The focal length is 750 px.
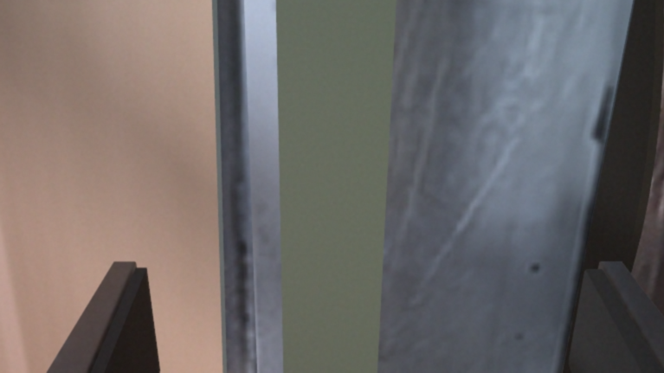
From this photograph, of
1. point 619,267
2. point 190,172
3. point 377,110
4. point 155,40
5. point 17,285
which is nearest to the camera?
point 377,110

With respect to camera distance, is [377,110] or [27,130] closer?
[377,110]

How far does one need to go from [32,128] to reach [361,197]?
192 millimetres

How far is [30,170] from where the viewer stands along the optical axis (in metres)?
0.27

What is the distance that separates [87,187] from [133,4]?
0.07 meters

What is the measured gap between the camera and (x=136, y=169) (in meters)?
0.27

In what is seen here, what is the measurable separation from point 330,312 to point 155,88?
162 millimetres

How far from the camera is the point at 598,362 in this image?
0.13 meters

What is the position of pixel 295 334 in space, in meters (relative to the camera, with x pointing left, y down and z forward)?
(0.006, 0.023, 0.116)

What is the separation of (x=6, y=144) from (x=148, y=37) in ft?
0.22

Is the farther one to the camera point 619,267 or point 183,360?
point 183,360

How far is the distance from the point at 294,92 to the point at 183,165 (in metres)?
0.18

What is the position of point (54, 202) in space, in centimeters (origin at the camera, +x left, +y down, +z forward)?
(10.2, 0.6, 27.5)

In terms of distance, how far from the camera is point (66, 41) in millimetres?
249

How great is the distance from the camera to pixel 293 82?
0.10 metres

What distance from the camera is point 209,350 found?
1.002 ft

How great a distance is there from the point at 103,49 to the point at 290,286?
0.17m

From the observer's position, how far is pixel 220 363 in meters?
0.31

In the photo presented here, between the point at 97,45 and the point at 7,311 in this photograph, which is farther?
the point at 7,311

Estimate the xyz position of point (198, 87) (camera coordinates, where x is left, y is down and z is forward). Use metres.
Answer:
(0.045, -0.034, 0.256)

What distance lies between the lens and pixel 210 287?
29.2 cm

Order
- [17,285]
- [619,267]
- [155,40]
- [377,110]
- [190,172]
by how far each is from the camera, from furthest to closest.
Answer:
[17,285]
[190,172]
[155,40]
[619,267]
[377,110]

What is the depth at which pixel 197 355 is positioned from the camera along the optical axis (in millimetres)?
307
